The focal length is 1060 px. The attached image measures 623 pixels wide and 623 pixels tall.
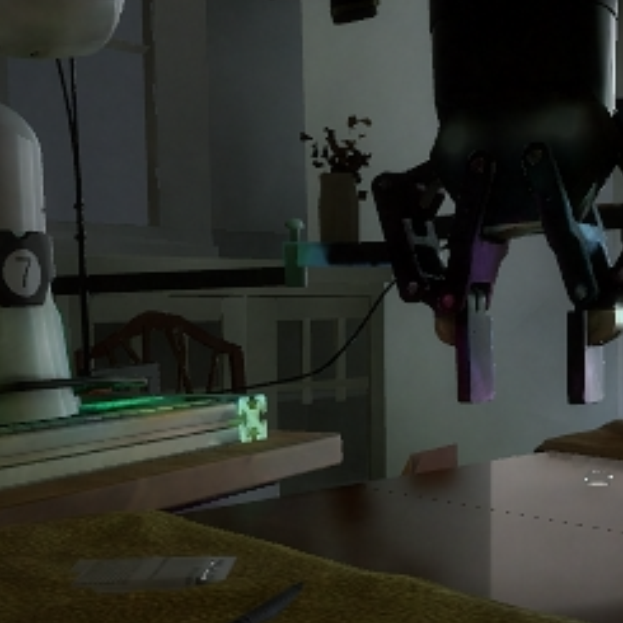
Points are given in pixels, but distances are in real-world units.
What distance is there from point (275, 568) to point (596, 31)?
0.922 feet

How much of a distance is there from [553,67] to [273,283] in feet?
2.81

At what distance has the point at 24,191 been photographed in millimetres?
799

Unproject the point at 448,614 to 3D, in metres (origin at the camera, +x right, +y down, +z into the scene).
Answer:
(0.056, 0.123, 0.420)

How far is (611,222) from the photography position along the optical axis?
1.08m

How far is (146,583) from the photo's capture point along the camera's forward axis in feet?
1.56

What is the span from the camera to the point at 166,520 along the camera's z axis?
24.78 inches

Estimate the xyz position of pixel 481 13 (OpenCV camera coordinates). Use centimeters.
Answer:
(6.6, -11.4, 41.4)

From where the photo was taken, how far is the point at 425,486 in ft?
2.47

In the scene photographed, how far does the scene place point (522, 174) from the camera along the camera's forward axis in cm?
43.1

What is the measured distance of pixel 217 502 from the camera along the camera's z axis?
0.86m

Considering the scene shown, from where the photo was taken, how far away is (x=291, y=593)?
43.9cm

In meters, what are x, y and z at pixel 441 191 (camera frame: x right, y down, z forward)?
(0.058, -0.053, 0.477)

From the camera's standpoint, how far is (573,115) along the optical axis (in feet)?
1.37

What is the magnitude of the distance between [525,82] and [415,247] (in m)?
0.09
